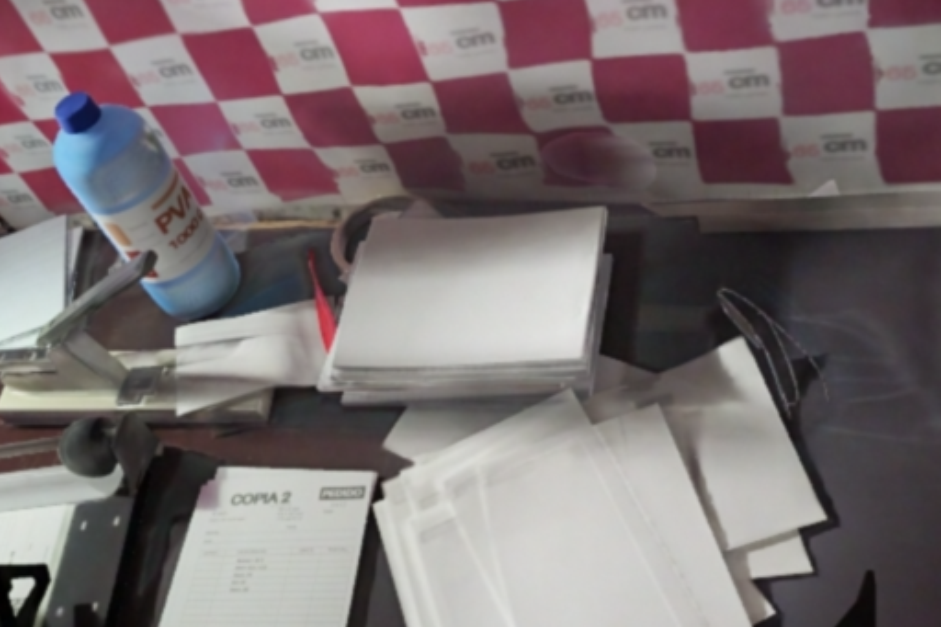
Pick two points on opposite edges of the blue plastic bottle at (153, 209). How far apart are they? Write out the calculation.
True span ≈ 7.4 cm
Edge pixels: (110, 238), (187, 187)
Span in the image = √((187 − 110)² + (238 − 187)²) = 92 px
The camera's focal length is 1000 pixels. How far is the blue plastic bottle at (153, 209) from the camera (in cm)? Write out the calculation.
Depth = focal length × true span ÷ span in the image = 1000 × 7.4 ÷ 92 = 80.4 cm
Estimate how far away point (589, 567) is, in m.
0.65
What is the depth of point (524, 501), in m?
0.69
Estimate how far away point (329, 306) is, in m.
0.86
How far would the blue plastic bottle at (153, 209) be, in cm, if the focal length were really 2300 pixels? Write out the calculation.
Depth = focal length × true span ÷ span in the image = 2300 × 7.4 ÷ 92 = 185.0 cm
